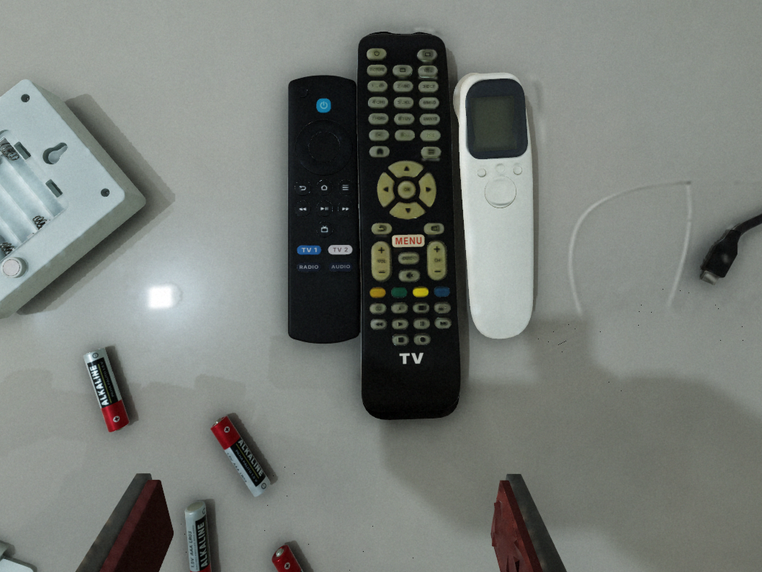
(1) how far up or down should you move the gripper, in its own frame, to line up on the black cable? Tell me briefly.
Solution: 12 mm up.
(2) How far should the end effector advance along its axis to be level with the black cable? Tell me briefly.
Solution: 133 mm in the pointing direction.
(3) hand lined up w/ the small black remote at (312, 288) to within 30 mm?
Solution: yep
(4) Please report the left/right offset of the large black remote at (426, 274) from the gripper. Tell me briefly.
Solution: 43 mm to the right, roughly.
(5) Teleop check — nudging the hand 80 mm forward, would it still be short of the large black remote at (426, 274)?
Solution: yep
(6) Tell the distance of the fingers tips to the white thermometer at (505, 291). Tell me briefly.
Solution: 138 mm away.
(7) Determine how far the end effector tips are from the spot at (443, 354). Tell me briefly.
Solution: About 115 mm from the spot at (443, 354).
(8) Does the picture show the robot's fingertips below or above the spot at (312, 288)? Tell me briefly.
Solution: The robot's fingertips appear below the spot at (312, 288) in the picture.
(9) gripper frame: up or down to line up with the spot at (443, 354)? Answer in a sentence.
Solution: It's down.
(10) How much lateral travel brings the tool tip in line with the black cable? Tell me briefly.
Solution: Maybe 213 mm to the right.
